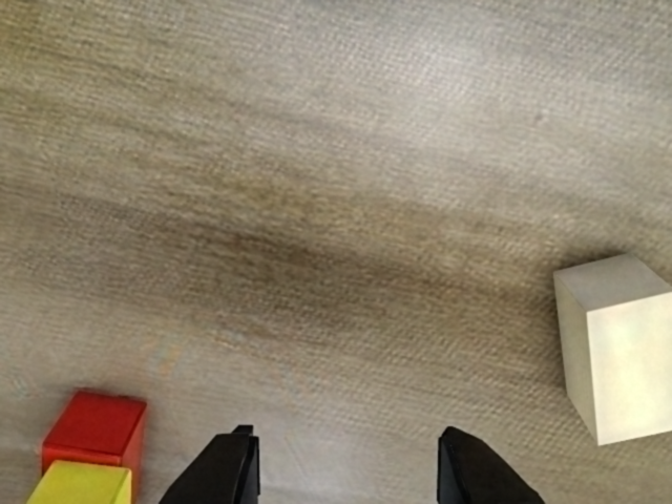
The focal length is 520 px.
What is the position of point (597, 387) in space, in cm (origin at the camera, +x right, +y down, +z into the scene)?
(9.1, 4.7, 18.3)

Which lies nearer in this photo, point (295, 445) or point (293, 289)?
point (293, 289)

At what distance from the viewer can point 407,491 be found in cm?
24.6

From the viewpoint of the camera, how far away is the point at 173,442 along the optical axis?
0.761ft

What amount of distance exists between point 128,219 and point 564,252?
0.521 feet

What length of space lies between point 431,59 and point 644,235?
0.335 ft

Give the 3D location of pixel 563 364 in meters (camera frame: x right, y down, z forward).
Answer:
(0.093, 0.046, 0.215)

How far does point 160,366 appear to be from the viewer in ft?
0.704

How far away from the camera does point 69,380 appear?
0.713 ft

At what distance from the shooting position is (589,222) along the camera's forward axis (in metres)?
0.189

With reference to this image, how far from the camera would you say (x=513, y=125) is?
0.174 meters

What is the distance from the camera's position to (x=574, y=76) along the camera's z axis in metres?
0.167

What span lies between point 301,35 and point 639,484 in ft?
0.808

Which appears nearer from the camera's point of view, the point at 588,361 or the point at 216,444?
the point at 216,444

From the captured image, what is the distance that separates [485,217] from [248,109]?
3.56 inches

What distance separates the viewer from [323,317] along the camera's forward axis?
205 millimetres
